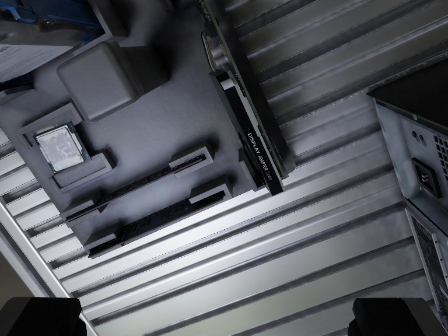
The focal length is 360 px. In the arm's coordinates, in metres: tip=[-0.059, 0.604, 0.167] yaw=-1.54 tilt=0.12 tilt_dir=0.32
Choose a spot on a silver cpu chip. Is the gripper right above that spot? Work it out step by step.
Silver cpu chip: at (66, 150)
Spot straight below the gripper: (231, 120)
Error right in the image: about -0.140 m
Error up in the image: about -0.025 m
Image right, in the arm's axes = (cos(yaw), sin(yaw)) = (cos(-1.54), sin(-1.54)) = (0.031, -1.000)
Image up, in the arm's axes = (-sin(yaw), cos(yaw)) = (1.000, 0.031)
Move = error right * image right + error up * image up = -0.140 * (0.031, -1.000) + (-0.025) * (1.000, 0.031) = (-0.029, 0.139) m
Goal = tip + move = (-0.059, 0.604) + (-0.029, 0.139) = (-0.088, 0.743) m
Distance to move = sqrt((-0.029)^2 + 0.139^2) = 0.142 m
Lined up (within 0.02 m)? 0.142 >= 0.02, so no
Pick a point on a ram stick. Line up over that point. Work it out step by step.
Ram stick: at (104, 199)
Spot straight below the gripper: (231, 120)
Error right in the image: about -0.109 m
Error up in the image: about -0.066 m
Image right, in the arm's axes = (cos(yaw), sin(yaw)) = (cos(-1.54), sin(-1.54)) = (0.031, -1.000)
Image up, in the arm's axes = (-sin(yaw), cos(yaw)) = (1.000, 0.031)
Move = error right * image right + error up * image up = -0.109 * (0.031, -1.000) + (-0.066) * (1.000, 0.031) = (-0.069, 0.107) m
Goal = tip + move = (-0.059, 0.604) + (-0.069, 0.107) = (-0.128, 0.711) m
Distance to move = sqrt((-0.069)^2 + 0.107^2) = 0.127 m
Lined up before moving (within 0.02 m)? 0.127 >= 0.02, so no
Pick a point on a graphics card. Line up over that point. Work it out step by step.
Graphics card: at (254, 149)
Spot straight below the gripper: (231, 120)
Error right in the image: about 0.016 m
Error up in the image: about -0.003 m
Image right, in the arm's axes = (cos(yaw), sin(yaw)) = (cos(-1.54), sin(-1.54)) = (0.031, -1.000)
Image up, in the arm's axes = (-sin(yaw), cos(yaw)) = (1.000, 0.031)
Move = error right * image right + error up * image up = 0.016 * (0.031, -1.000) + (-0.003) * (1.000, 0.031) = (-0.003, -0.016) m
Goal = tip + move = (-0.059, 0.604) + (-0.003, -0.016) = (-0.062, 0.588) m
Distance to move = sqrt((-0.003)^2 + (-0.016)^2) = 0.016 m
Lined up before moving (within 0.02 m)? 0.016 < 0.02, so yes
